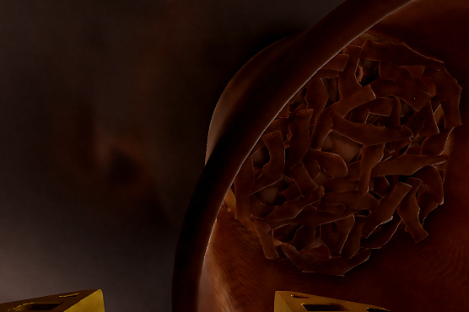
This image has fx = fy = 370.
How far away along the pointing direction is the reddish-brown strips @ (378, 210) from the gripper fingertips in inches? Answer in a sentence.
The fingertips would draw level with the reddish-brown strips @ (378, 210) after a forward move of 6.7 in.
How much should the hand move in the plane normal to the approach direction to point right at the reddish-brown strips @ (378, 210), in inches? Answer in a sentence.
To center the reddish-brown strips @ (378, 210) on the tool axis, the gripper moves 5.5 in to the right and 0.8 in down.
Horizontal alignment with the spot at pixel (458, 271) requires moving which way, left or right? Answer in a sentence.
Compared with the jaws, the spot at pixel (458, 271) is off to the right.
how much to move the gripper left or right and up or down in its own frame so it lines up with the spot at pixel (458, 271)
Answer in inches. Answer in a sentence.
To line the gripper up with the spot at pixel (458, 271) in its own frame, it should move 7.6 in to the right and 2.4 in down.
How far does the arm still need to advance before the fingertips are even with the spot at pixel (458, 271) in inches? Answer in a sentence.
Only counting the approach direction, the spot at pixel (458, 271) is forward of the fingertip plane by 5.6 in.
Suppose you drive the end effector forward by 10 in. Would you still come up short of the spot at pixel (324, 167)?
no
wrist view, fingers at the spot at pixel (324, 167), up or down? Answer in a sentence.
Going by the hand-eye camera, the hand must shift toward the spot at pixel (324, 167) up.
